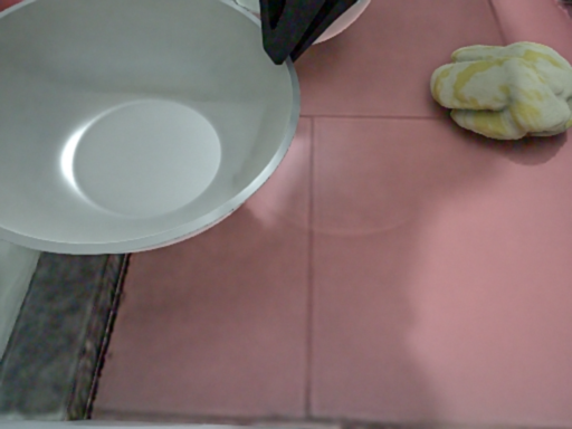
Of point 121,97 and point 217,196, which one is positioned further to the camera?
point 121,97

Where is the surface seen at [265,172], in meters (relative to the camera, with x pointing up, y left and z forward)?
(0.016, 0.008, 0.143)

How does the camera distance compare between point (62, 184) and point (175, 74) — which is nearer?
point (62, 184)

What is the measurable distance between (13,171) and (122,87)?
0.250 ft

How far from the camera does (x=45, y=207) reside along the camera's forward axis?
0.170 meters

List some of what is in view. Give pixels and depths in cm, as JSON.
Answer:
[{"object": "yellowish white dish cloth", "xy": [512, 82], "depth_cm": 25.0}]

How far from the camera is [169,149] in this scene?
20.4 centimetres

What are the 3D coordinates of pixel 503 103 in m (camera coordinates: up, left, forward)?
(0.076, -0.148, 0.249)

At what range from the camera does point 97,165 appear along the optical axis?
19.4cm

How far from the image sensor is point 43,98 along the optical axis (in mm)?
193

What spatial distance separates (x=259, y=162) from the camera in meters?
0.184

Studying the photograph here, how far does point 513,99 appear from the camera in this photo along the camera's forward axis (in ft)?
0.813

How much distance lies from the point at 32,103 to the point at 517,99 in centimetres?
29.3

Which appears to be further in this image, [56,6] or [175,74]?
[175,74]

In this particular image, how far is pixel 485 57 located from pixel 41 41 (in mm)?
287

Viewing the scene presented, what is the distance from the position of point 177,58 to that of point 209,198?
0.091 m

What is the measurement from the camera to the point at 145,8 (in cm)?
20.0

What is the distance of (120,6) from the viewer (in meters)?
0.197
